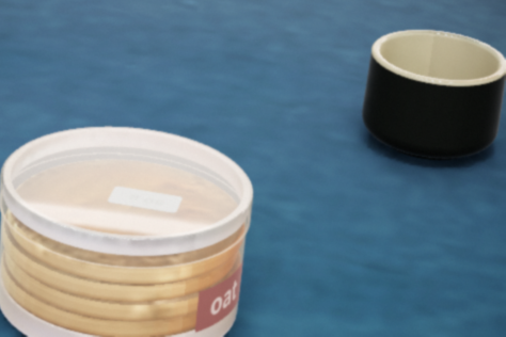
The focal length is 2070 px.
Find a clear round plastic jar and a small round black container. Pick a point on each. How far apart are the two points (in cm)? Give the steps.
Clear round plastic jar: pixel (111, 201), depth ~ 70.5 cm
Small round black container: pixel (448, 89), depth ~ 85.0 cm
Offset in the image plane ~ 14.1 cm
Depth offset = 85.0 - 70.5 = 14.5 cm
Straight-line distance = sqrt(offset in the image plane**2 + depth offset**2) = sqrt(14.1**2 + 14.5**2) = 20.2 cm
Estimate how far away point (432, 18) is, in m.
1.026
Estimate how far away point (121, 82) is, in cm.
92.1
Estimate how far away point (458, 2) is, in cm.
104.9
